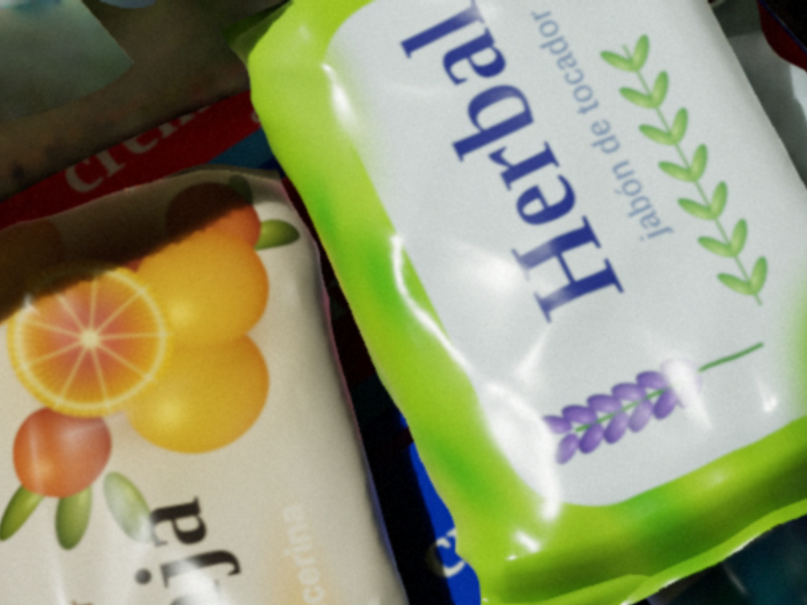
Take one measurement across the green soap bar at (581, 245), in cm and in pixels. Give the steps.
True size: about 5.9 cm
Endpoints: (366, 344), (787, 151)
Size in the image = sqrt((787 - 366)^2 + (344 - 151)^2) = 463 px
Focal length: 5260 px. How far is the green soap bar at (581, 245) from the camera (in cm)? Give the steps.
Distance = focal length * true size / size in the image = 5260 * 5.9 / 463 = 67.0 cm
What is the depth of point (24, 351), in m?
0.69
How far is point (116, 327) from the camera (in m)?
0.69
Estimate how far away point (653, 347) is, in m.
0.66
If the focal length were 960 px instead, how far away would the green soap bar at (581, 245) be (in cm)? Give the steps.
Distance = focal length * true size / size in the image = 960 * 5.9 / 463 = 12.2 cm
